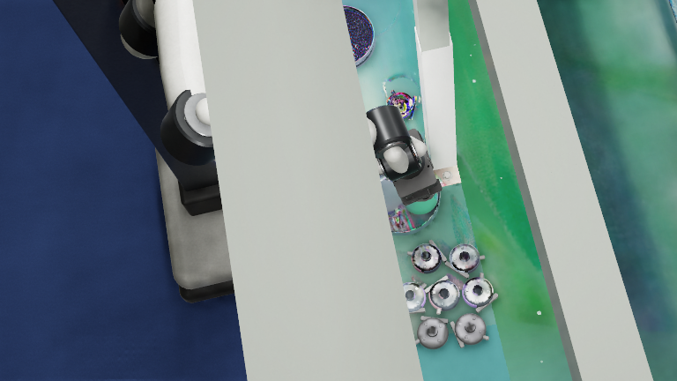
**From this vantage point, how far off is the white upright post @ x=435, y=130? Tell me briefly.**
1.64 m or so.

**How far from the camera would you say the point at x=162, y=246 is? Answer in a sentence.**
The depth is 2.61 m.

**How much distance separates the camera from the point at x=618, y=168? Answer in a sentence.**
The depth is 1.75 m.

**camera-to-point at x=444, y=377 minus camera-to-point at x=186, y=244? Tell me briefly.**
Roughly -0.74 m.

